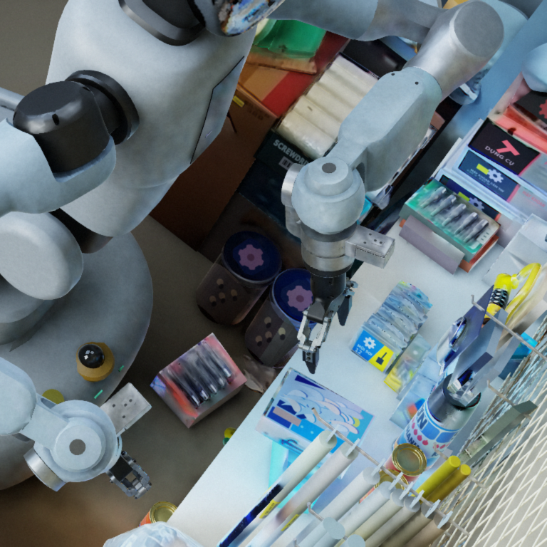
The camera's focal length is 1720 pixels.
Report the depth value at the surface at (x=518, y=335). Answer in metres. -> about 2.29 m
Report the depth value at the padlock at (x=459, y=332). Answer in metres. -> about 2.29 m
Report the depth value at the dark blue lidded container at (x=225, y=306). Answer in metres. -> about 3.07 m
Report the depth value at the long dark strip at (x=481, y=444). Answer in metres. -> about 2.28 m
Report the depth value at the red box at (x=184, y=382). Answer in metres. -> about 2.97 m
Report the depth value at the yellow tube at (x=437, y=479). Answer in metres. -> about 2.19 m
